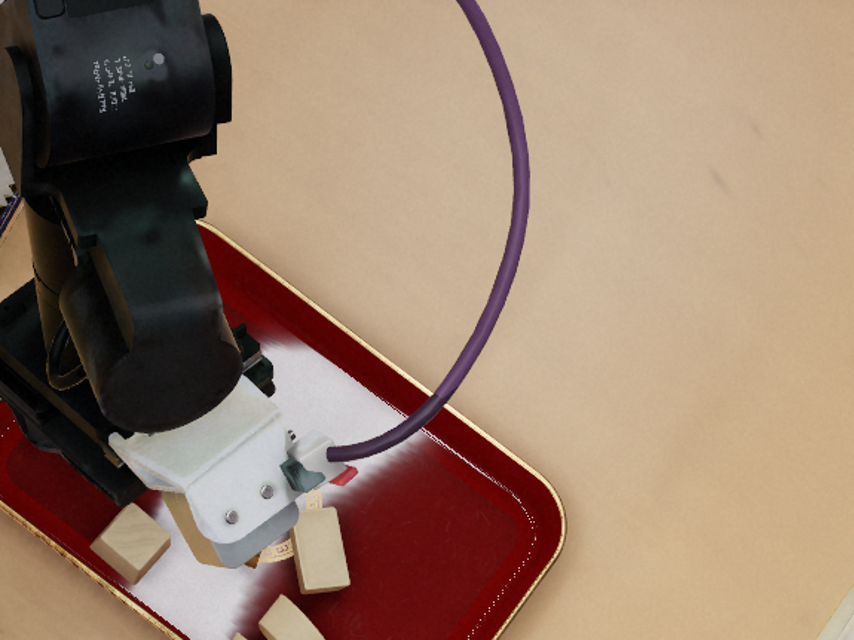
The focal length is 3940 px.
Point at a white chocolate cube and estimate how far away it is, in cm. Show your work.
Pixel: (146, 538)
Opposite edges: (111, 566), (153, 519)
Size in pixels = √((153 − 111)² + (566 − 519)²) = 63 px
True size ≈ 2.8 cm
Distance = focal length × true size / size in pixels = 3940 × 2.8 / 63 = 175.1 cm
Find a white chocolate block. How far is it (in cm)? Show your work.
Pixel: (321, 566)
Opposite edges: (310, 509), (326, 592)
Size in pixels = √((326 − 310)² + (592 − 509)²) = 85 px
True size ≈ 3.8 cm
Distance = focal length × true size / size in pixels = 3940 × 3.8 / 85 = 176.1 cm
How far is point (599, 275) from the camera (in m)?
1.818
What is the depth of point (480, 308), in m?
1.803
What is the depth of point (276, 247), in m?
1.797
